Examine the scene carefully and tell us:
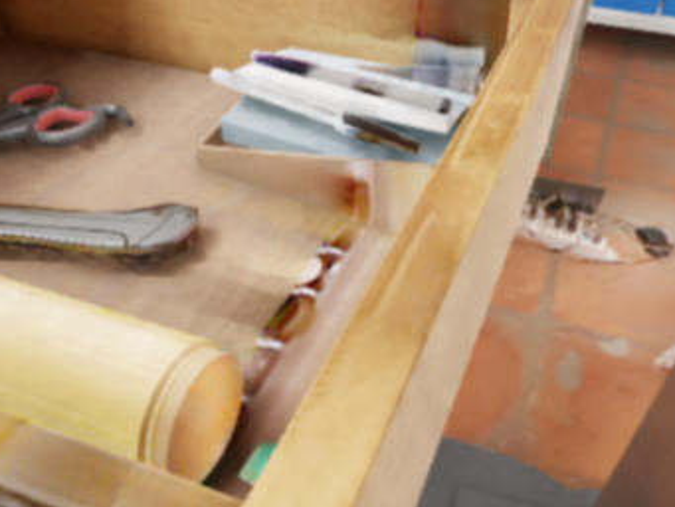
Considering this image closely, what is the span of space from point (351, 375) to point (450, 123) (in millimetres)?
211

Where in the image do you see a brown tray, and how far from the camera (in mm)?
(379, 185), 279 mm

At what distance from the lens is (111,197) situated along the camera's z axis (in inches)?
12.32

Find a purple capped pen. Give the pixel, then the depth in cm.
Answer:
(349,78), 33.2 cm

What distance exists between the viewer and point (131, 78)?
413 mm

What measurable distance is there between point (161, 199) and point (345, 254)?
0.096 meters

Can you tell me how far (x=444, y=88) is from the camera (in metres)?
0.349

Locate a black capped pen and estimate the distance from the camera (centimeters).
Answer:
[309,111], 32.4 centimeters

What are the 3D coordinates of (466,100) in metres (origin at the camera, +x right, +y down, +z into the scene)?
(0.066, -0.076, 0.339)

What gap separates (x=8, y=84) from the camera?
0.407 m

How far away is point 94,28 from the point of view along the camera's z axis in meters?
0.437

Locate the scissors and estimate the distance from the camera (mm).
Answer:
[22, 127], 345 mm

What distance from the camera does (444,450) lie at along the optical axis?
78.7 cm

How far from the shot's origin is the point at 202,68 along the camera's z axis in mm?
422

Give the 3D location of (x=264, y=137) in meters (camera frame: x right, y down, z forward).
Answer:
(-0.037, -0.056, 0.335)

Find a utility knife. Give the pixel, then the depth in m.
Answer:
(171, 228), 0.266 m

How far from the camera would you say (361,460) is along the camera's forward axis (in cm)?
10.8
